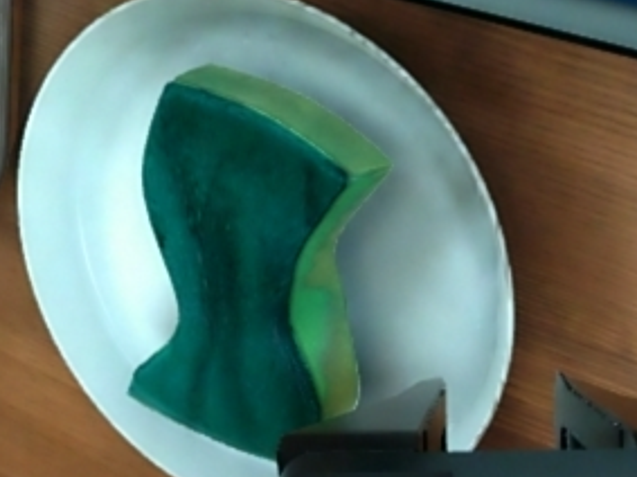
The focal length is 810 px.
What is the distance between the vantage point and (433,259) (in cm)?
25.6

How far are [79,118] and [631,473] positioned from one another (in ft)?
0.803

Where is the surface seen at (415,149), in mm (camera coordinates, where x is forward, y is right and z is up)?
(248, 30, 27)

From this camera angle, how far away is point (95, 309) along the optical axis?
13.06 inches

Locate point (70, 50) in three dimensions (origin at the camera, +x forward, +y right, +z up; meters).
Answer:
(0.277, -0.076, 0.059)

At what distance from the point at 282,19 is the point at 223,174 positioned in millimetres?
52

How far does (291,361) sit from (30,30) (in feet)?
0.520

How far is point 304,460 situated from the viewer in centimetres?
11.7

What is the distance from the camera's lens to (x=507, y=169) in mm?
242

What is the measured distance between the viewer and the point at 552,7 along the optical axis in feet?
0.635

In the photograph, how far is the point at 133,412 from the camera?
327 mm

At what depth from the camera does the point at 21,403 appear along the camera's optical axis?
1.274 feet

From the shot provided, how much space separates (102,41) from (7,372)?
0.176 metres

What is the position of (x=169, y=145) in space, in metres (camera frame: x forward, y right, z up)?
(0.251, -0.042, 0.027)

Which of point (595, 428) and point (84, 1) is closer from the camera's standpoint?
point (595, 428)

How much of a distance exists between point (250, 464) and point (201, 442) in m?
0.022

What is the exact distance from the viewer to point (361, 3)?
25.0 centimetres

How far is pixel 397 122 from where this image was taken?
249 millimetres

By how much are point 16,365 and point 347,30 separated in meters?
0.235
